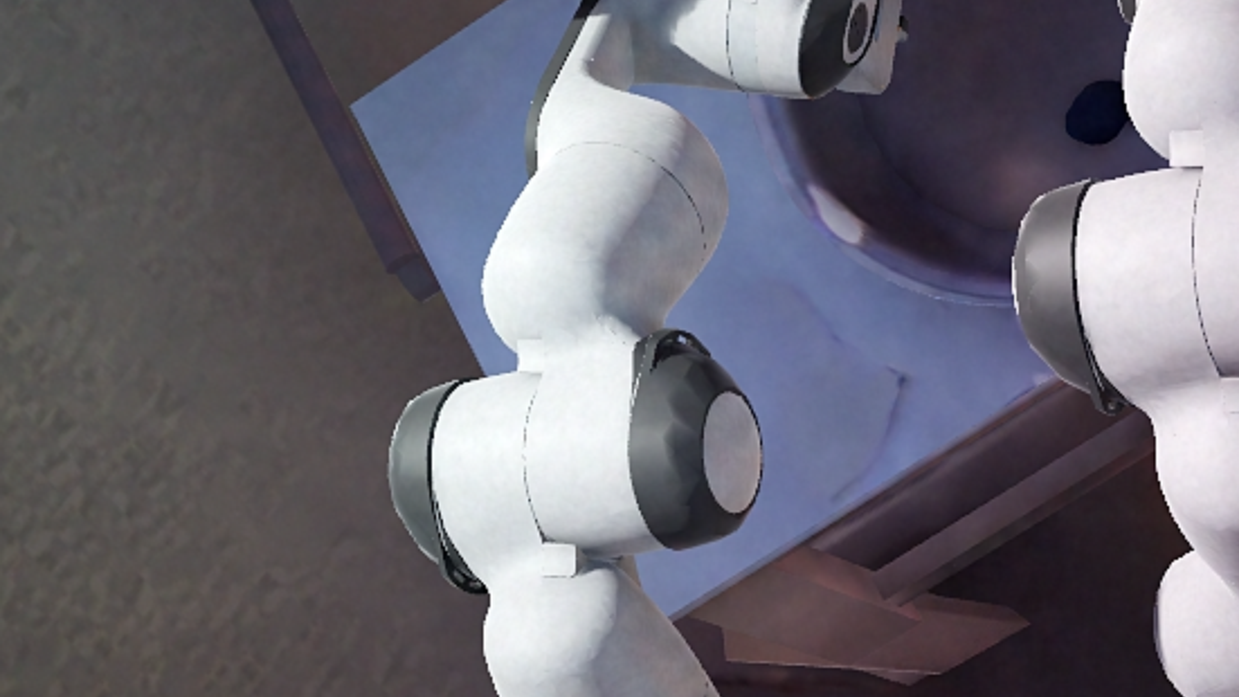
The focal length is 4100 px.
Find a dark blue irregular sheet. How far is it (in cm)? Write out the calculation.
Location: (1102, 120)
Edges: (1097, 80), (1097, 143)
Size in pixels = 143 - 80 = 63 px
Real size ~ 4.3 cm
Distance = focal length * real size / size in pixels = 4100 * 4.3 / 63 = 279.8 cm
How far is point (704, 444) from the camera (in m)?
2.232
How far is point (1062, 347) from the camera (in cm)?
209.8
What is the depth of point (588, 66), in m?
2.478
